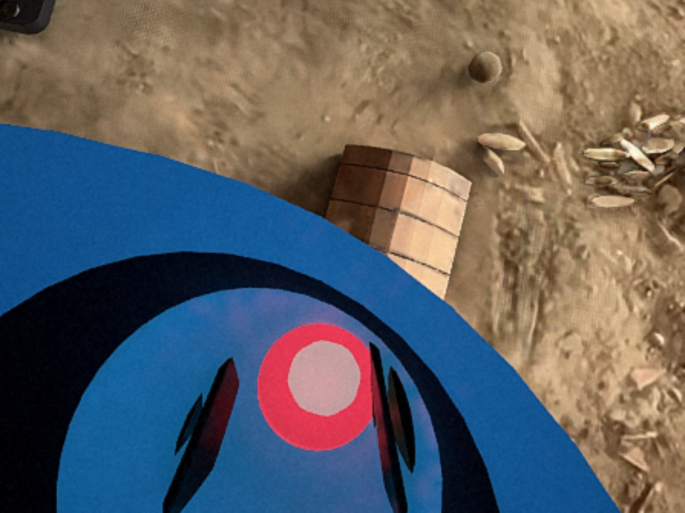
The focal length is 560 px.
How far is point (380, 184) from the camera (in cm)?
28.3
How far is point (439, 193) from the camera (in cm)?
28.8
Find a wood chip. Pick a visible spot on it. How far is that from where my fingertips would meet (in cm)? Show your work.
Where the fingertips would meet: pixel (312, 338), depth: about 10.1 cm
Wood chip: pixel (503, 144), depth: about 31.5 cm
Ahead = object depth - fingertip depth = 31.5 - 10.1 = 21.4 cm
Right of the fingertips: about 9.5 cm
Down from the fingertips: about -6.4 cm
Distance = sqrt(ahead^2 + right^2 + down^2) = sqrt(21.4^2 + 9.5^2 + (-6.4)^2) = 24.3 cm
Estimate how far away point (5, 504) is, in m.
0.034
